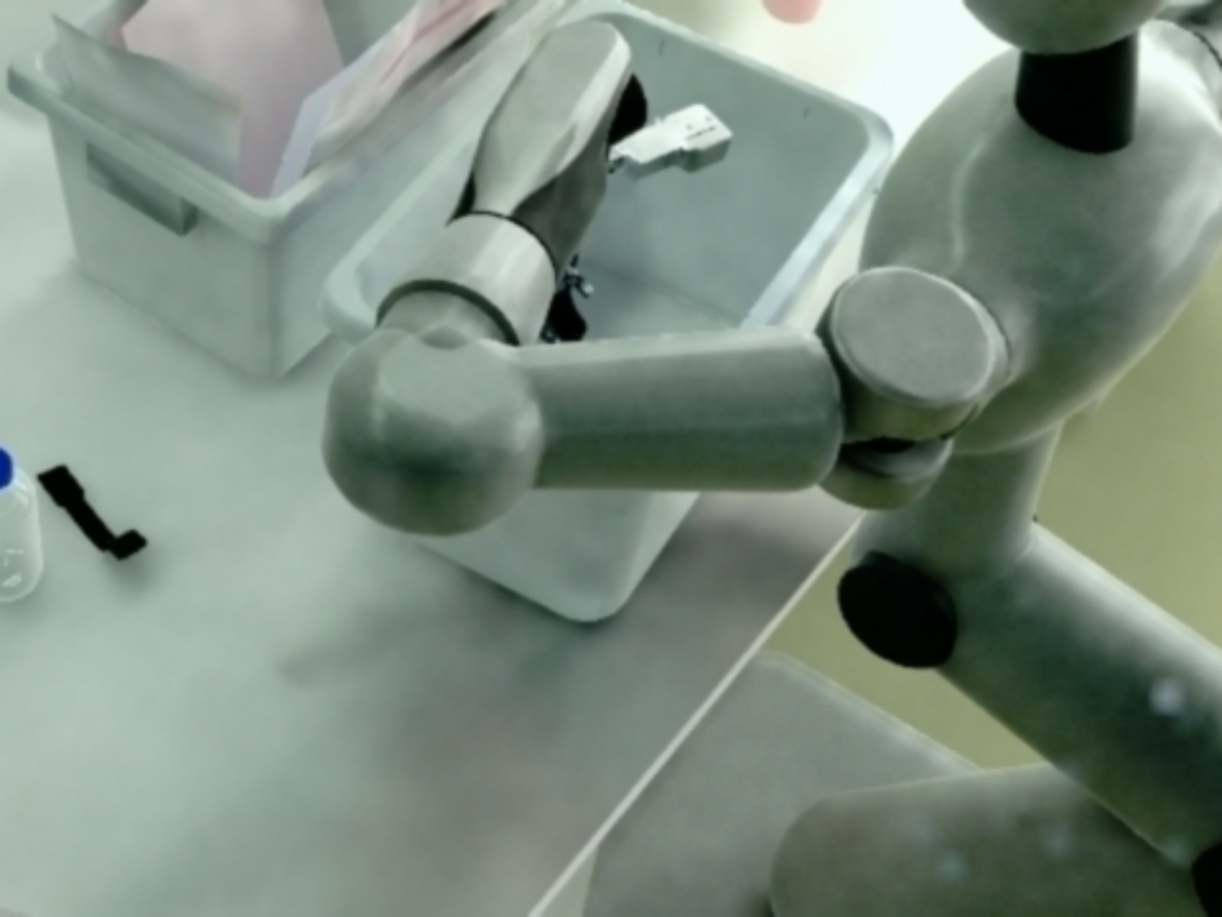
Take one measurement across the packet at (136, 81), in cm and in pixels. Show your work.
True size ≈ 17.1 cm
Edges: (56, 33), (238, 142)
Size in the image = √((238 − 56)² + (142 − 33)²) = 212 px
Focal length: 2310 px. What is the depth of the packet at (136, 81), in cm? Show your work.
Distance = focal length × true size / size in the image = 2310 × 17.1 / 212 = 186.3 cm
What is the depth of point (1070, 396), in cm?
150.9
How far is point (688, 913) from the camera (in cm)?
222.2
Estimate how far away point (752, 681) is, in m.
2.40
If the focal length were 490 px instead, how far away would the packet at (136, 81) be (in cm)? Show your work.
Distance = focal length × true size / size in the image = 490 × 17.1 / 212 = 39.5 cm
